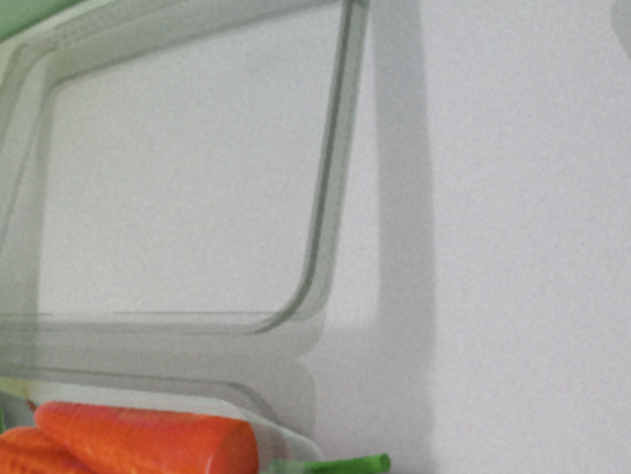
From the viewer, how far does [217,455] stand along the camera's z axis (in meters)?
0.22

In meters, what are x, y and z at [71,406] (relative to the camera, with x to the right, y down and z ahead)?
(-0.105, 0.071, 0.282)

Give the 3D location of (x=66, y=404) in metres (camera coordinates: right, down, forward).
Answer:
(-0.109, 0.072, 0.286)

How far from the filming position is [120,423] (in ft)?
0.83

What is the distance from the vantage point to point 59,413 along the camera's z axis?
283mm

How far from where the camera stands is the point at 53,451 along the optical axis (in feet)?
0.90

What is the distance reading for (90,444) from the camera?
0.26m

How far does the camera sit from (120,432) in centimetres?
24.9

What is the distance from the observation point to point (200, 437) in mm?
225

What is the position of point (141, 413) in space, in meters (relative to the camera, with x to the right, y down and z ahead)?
(-0.065, 0.066, 0.251)

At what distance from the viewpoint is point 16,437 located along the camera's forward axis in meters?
0.29

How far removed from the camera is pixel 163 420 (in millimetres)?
240

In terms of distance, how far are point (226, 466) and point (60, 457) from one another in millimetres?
98
